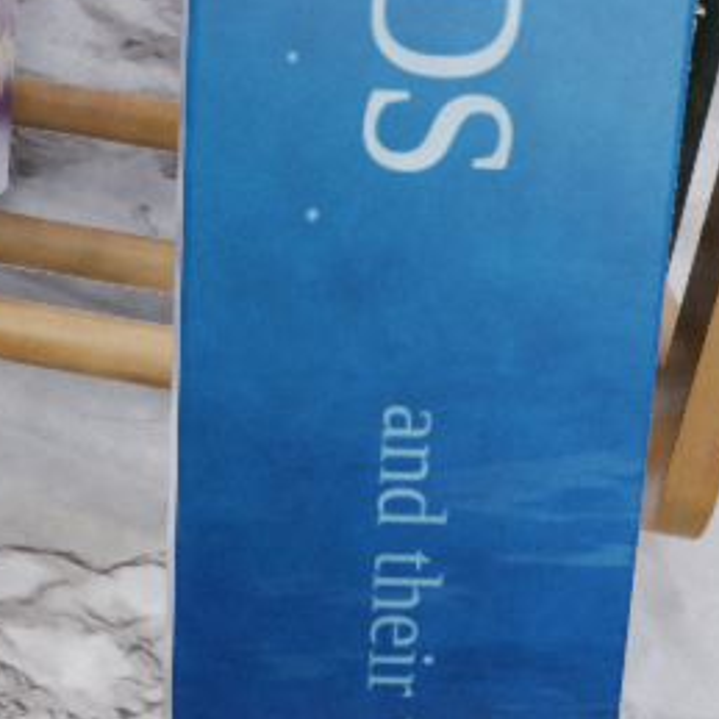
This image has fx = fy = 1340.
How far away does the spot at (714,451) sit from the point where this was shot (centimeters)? 26 cm
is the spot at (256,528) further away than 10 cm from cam no
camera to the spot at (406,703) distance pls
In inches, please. 3 in
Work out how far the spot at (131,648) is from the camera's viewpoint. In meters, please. 0.36 m
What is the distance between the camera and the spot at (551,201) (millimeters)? 71 mm
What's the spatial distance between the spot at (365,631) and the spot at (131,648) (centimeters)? 30 cm
